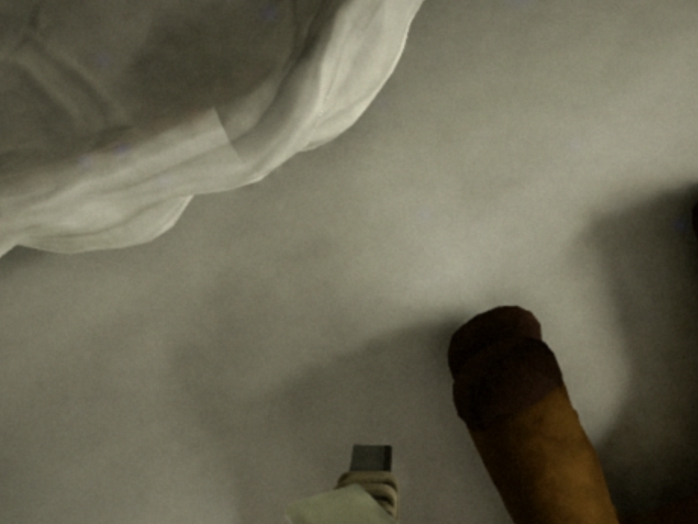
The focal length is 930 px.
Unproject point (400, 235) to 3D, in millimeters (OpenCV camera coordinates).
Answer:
(15, -8, 262)

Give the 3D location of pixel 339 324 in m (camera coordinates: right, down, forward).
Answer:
(-0.003, 0.018, 0.267)

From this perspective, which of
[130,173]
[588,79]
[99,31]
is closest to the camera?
[130,173]

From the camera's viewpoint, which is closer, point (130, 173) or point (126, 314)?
point (130, 173)

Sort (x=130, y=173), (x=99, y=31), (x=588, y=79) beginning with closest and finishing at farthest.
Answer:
(x=130, y=173) < (x=99, y=31) < (x=588, y=79)

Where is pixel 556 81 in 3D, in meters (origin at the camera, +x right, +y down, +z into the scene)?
(0.057, -0.050, 0.255)

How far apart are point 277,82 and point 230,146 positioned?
0.057 feet

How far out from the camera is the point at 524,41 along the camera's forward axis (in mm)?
253

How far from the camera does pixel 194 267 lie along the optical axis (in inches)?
10.43

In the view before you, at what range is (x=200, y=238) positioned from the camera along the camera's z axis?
0.264 m

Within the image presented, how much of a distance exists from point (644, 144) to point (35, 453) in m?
0.196

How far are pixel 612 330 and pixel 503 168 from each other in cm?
5.7

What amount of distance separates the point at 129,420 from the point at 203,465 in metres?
0.025

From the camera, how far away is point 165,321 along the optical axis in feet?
0.878

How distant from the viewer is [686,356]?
267mm

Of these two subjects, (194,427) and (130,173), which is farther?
(194,427)

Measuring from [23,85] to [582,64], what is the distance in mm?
148

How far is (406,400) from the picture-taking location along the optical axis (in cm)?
27.1

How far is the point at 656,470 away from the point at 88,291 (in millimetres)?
174

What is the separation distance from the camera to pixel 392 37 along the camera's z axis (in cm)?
20.5

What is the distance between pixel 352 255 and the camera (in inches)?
10.38

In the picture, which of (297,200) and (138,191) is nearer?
(138,191)

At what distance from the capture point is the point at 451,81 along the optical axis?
0.255 meters
